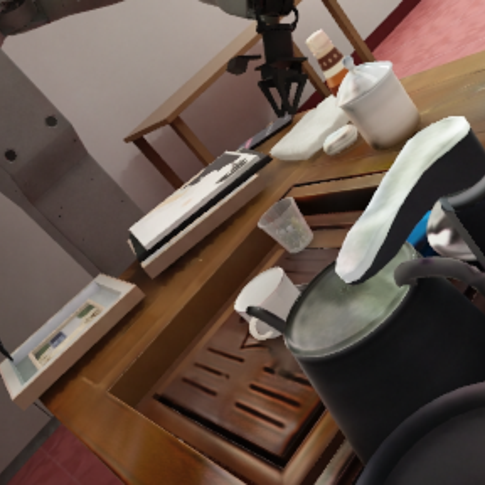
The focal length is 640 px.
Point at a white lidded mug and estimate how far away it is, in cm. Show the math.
Pixel: (383, 113)
Endpoints: (368, 91), (405, 141)
Apparent size = sqrt((405 - 368)**2 + (141 - 91)**2) = 62 px
True size ~ 8.8 cm
Distance from the camera = focal length * true size / apparent size = 640 * 8.8 / 62 = 90.8 cm
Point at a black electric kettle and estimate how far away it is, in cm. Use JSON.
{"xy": [458, 165], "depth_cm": 39.0}
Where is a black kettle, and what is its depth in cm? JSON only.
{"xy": [445, 354], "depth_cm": 40.6}
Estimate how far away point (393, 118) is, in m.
0.876
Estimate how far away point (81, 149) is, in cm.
153.4
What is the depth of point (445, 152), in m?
0.385
